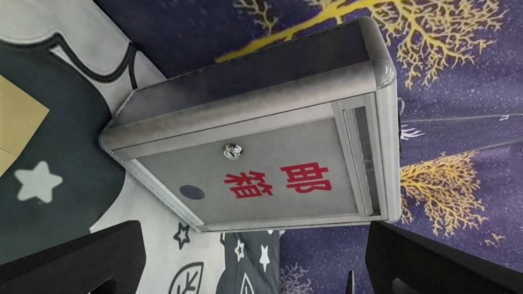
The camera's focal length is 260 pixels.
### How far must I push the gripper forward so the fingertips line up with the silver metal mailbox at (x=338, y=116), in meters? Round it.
0.14 meters

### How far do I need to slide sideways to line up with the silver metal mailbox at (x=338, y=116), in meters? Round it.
0.06 meters right

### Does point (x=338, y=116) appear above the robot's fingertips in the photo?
yes

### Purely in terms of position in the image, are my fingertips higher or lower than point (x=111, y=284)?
higher

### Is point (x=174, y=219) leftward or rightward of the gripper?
left

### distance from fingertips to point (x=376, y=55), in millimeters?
162 millimeters

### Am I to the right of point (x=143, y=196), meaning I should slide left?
yes

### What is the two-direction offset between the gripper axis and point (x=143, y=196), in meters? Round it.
0.14 meters left / 0.11 meters down

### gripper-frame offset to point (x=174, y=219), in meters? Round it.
0.12 meters left / 0.16 meters down / 0.25 meters forward

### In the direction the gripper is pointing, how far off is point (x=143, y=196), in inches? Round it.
9 inches

